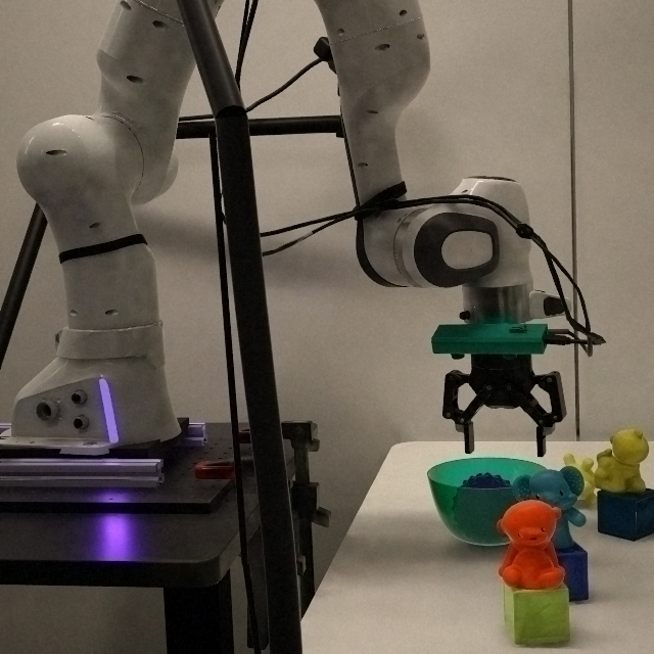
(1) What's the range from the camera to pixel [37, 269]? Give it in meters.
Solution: 2.06
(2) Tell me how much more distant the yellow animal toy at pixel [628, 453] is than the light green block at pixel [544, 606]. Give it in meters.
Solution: 0.28
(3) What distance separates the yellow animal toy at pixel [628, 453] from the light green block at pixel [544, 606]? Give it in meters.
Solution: 0.34
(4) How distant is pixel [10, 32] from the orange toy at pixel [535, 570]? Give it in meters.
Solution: 1.41
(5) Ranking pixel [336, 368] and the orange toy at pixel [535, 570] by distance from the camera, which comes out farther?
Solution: pixel [336, 368]
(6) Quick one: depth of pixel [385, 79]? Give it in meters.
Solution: 1.24
